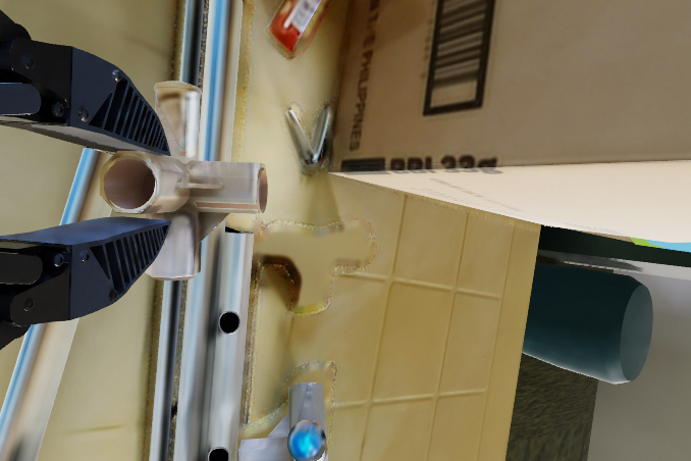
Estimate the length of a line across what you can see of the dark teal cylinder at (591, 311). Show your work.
Real span ~ 44.8 cm
Opposite edges: (581, 374), (598, 270)
Span in pixels = sqrt((598 - 581)**2 + (374 - 270)**2) = 105 px
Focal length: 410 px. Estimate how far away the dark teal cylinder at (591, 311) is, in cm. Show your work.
Depth = focal length * real span / span in pixels = 410 * 44.8 / 105 = 174.9 cm
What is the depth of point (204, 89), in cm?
24.7
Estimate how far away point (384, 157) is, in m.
0.271
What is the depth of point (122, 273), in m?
0.145
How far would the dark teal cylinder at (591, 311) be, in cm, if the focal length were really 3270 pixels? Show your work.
Depth = focal length * real span / span in pixels = 3270 * 44.8 / 105 = 1395.2 cm
